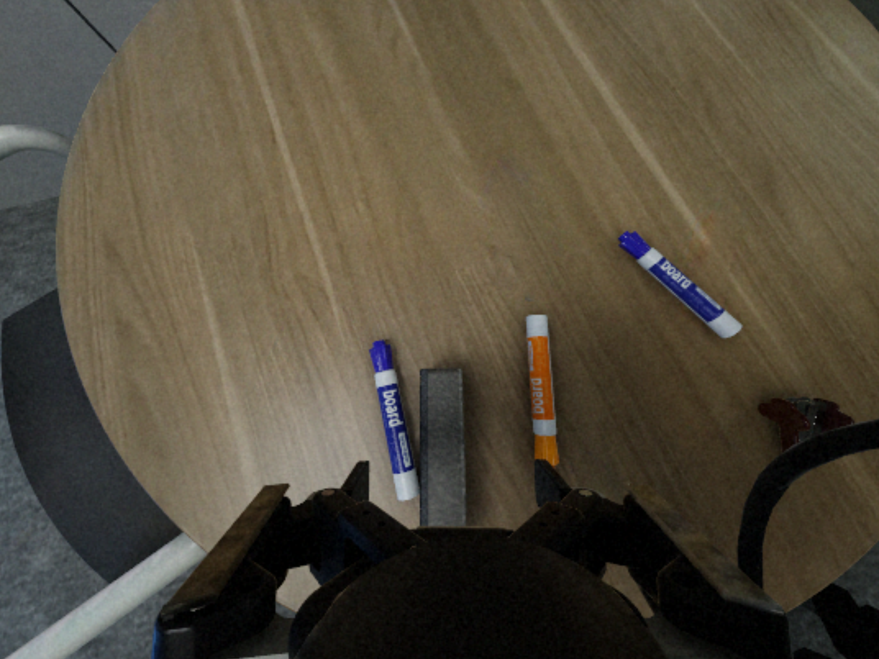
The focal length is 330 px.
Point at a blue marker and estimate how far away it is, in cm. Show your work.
Pixel: (400, 438)
Endpoints: (384, 370), (409, 499)
Apparent size = sqrt((409 - 384)^2 + (499 - 370)^2) = 131 px
True size ≈ 9.5 cm
Distance = focal length * true size / apparent size = 330 * 9.5 / 131 = 23.9 cm
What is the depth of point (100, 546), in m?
0.472
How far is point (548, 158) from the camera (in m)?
0.337
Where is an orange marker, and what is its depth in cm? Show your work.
Pixel: (538, 322)
Endpoints: (535, 315), (545, 436)
Apparent size = sqrt((545 - 535)^2 + (436 - 315)^2) = 121 px
True size ≈ 9.4 cm
Distance = focal length * true size / apparent size = 330 * 9.4 / 121 = 25.6 cm
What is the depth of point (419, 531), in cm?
10.8
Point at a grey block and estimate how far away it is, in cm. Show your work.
Pixel: (440, 495)
Endpoints: (420, 446), (463, 446)
Apparent size = 463 - 420 = 43 px
True size ≈ 2.9 cm
Distance = focal length * true size / apparent size = 330 * 2.9 / 43 = 22.3 cm
